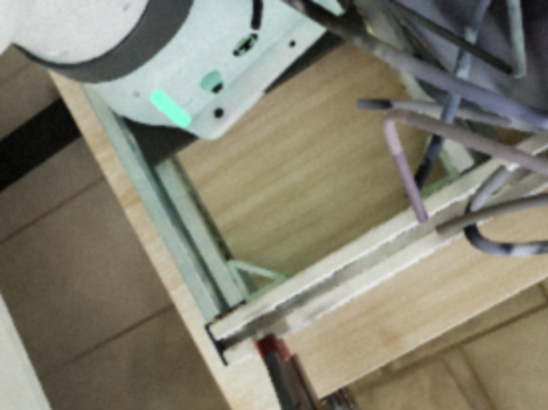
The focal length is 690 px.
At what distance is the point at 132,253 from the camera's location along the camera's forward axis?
1.433 metres

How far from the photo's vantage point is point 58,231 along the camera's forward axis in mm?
1478

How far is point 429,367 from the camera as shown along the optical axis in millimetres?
1273

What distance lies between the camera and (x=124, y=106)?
1.789 ft

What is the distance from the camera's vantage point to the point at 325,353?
574mm

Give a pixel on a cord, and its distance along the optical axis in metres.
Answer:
[399,114], 0.403 metres

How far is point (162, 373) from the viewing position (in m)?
1.396

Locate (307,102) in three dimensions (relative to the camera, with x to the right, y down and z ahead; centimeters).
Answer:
(2.8, -8.5, 59.5)

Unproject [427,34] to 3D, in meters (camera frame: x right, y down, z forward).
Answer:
(0.106, -0.117, 0.494)

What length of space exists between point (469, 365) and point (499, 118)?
876 millimetres

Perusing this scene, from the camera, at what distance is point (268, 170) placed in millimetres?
599

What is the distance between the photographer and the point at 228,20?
1.586 ft
